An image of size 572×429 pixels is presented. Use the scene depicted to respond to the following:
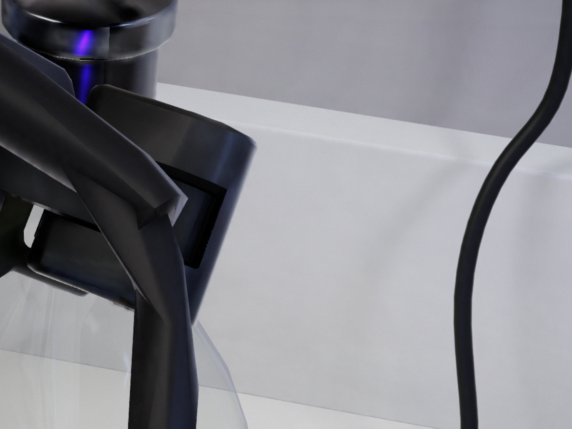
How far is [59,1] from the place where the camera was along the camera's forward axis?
0.32 metres

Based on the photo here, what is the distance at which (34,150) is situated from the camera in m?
0.16

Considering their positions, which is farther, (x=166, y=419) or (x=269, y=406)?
(x=269, y=406)

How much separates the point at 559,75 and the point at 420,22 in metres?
0.06

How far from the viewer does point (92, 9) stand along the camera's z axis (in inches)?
12.43

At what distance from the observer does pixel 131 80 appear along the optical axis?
326 mm

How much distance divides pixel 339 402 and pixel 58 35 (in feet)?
1.15

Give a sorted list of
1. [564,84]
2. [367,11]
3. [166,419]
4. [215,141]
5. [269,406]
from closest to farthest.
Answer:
[166,419] < [215,141] < [564,84] < [367,11] < [269,406]

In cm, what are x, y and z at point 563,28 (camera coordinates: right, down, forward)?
(8.4, -5.7, 55.2)

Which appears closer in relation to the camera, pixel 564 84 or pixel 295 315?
pixel 564 84

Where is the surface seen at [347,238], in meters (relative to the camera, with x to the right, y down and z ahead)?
(0.021, 0.008, 0.611)

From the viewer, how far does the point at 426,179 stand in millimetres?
593

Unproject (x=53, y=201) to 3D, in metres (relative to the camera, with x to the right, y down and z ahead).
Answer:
(-0.030, -0.002, 0.234)

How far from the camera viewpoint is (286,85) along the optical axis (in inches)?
24.32

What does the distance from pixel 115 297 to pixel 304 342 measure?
0.41 meters

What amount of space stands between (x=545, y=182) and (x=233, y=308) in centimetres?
12.1

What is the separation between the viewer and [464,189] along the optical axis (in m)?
0.59

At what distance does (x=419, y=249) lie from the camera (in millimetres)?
608

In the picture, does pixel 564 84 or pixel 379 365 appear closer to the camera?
pixel 564 84

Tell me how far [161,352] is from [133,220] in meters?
0.01

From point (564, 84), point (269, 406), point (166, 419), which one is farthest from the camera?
point (269, 406)

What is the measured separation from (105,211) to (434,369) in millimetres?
481

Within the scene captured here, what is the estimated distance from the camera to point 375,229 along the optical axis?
0.61m
